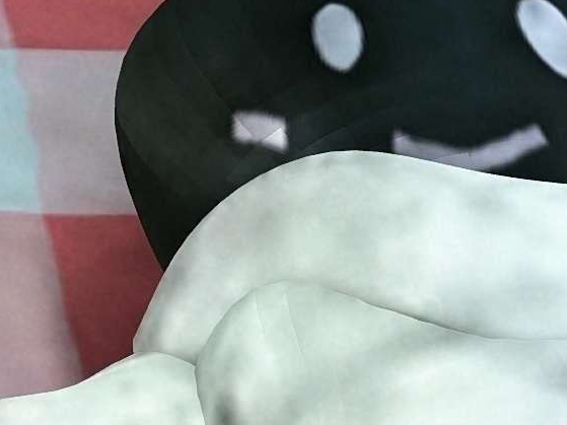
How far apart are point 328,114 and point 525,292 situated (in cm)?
3.5

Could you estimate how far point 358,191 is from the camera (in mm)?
249

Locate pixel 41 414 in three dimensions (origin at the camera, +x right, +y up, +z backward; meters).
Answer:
(-0.027, -0.022, -0.252)

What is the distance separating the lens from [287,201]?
25.4 cm

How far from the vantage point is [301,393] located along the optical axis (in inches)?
9.55

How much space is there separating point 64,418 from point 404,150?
0.160 ft

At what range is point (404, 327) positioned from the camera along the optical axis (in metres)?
0.242

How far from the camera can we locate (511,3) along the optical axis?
0.872 ft

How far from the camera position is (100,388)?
0.844 ft

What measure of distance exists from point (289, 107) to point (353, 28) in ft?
0.040

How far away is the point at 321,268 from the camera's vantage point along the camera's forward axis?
0.249 meters

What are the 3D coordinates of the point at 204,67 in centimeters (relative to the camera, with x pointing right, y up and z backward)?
(-0.9, 1.7, -26.7)

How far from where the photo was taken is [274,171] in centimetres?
25.8

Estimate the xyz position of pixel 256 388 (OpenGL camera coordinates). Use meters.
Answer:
(-0.003, -0.019, -0.247)

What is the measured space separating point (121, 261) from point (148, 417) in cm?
7.8

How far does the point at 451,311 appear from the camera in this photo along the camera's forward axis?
0.240 metres
